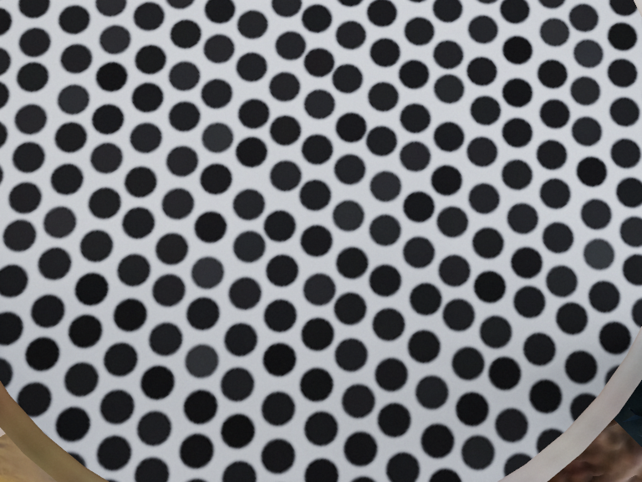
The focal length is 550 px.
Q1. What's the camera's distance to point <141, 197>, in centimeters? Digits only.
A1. 6.7

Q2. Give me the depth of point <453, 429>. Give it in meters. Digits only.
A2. 0.064

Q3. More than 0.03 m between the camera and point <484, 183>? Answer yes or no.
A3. yes

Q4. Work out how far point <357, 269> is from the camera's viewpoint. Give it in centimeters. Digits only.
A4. 6.6

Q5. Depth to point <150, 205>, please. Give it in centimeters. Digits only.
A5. 6.7

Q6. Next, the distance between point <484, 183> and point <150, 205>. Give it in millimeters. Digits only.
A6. 41

